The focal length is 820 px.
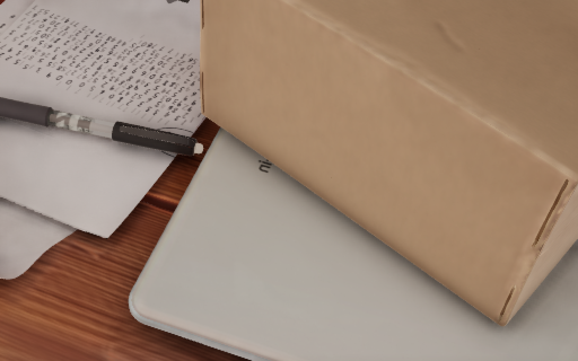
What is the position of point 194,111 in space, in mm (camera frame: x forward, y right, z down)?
(505, -58, -43)

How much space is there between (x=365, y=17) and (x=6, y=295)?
22.7 cm

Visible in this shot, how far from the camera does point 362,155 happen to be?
400 mm

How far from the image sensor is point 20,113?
0.48 metres

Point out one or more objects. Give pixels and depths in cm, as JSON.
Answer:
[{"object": "pen", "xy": [139, 132], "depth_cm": 47.2}]

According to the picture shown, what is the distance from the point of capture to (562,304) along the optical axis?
41.6cm

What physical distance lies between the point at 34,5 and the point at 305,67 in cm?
25.3

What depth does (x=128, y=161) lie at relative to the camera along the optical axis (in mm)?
475

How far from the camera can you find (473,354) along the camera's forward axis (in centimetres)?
39.3

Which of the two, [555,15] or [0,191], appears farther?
[0,191]

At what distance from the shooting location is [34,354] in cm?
39.7

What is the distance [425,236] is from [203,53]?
0.15 meters

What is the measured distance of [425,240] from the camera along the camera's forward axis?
15.91 inches

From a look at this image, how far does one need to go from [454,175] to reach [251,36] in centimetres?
12.3

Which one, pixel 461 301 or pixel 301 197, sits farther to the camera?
pixel 301 197

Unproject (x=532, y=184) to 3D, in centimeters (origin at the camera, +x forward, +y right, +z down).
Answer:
(33.5, 10.0, 0.2)

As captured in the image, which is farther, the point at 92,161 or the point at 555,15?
the point at 92,161

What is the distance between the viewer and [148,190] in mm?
462
